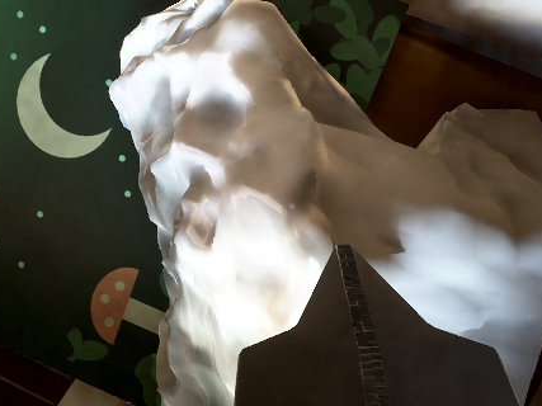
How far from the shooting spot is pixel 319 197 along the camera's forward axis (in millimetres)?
208

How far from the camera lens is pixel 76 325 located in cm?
33.7

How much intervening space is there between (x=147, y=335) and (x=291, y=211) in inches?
6.50

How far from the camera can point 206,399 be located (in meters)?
0.28

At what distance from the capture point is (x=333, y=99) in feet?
0.79

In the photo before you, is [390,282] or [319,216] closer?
[319,216]

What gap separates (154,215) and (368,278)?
19.8 centimetres

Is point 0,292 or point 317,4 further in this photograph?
point 0,292

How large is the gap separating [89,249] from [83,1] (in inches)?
4.18

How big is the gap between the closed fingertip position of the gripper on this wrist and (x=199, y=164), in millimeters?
136

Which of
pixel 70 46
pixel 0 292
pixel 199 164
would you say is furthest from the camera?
pixel 0 292

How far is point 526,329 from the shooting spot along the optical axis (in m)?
0.28

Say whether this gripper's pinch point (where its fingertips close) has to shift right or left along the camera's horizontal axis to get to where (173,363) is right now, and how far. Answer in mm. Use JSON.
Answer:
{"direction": "left", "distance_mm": 46}

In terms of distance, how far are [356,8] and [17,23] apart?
145mm

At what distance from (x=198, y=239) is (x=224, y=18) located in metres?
0.07

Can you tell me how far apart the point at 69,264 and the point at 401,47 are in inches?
6.85

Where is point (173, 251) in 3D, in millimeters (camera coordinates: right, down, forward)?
(-34, 17, 259)

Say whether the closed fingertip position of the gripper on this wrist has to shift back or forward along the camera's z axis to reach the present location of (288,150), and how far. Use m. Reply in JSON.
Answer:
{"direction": "forward", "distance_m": 0.095}

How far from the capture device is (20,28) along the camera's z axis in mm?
320

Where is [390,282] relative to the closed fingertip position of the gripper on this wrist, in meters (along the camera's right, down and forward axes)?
(0.024, 0.016, 0.100)

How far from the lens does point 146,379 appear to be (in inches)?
13.21

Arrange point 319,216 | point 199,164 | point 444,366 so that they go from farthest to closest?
point 199,164, point 319,216, point 444,366

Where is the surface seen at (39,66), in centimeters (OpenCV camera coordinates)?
(-9.9, -5.9, 32.2)

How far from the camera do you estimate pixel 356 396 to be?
6.4cm

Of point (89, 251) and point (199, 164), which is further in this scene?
point (89, 251)

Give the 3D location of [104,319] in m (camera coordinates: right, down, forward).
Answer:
(-0.074, 0.052, 0.334)

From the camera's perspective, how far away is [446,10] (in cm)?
28.3
